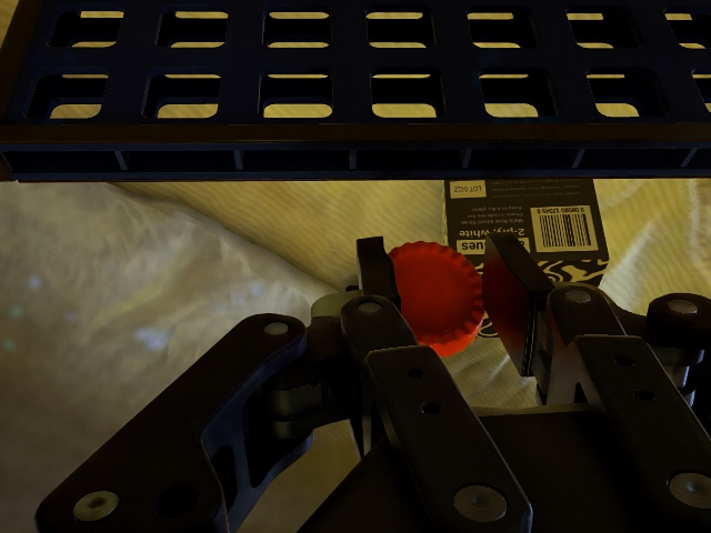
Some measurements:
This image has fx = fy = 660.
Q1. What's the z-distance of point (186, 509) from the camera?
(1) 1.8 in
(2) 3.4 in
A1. 2

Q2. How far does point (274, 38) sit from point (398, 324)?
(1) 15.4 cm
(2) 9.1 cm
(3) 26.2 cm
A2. 1

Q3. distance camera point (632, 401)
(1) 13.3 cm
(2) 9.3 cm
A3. 2

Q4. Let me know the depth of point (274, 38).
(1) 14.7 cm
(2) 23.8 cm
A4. 2

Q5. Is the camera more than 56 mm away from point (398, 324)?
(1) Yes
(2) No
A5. 1

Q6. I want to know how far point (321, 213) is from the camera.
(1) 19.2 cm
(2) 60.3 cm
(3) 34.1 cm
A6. 2

